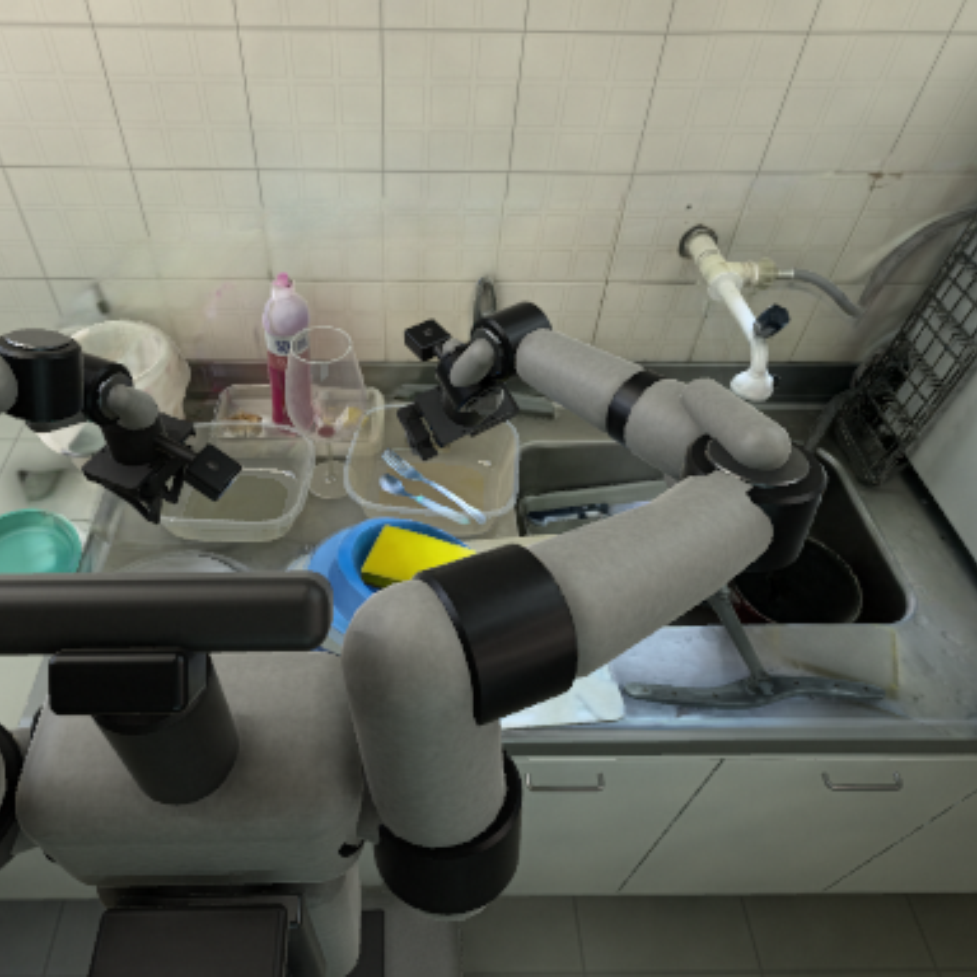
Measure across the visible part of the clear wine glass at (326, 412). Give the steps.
True size ≈ 9.9 cm
Edges: (287, 412), (366, 412)
Apparent size = 366 - 287 = 79 px
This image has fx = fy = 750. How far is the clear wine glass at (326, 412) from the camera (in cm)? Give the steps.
Depth = focal length * true size / apparent size = 750 * 9.9 / 79 = 94.0 cm
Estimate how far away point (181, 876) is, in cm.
46.5
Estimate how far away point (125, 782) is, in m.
0.415
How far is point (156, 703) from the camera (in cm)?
32.0
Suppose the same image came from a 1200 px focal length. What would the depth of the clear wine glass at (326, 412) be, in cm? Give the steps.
Depth = focal length * true size / apparent size = 1200 * 9.9 / 79 = 150.4 cm
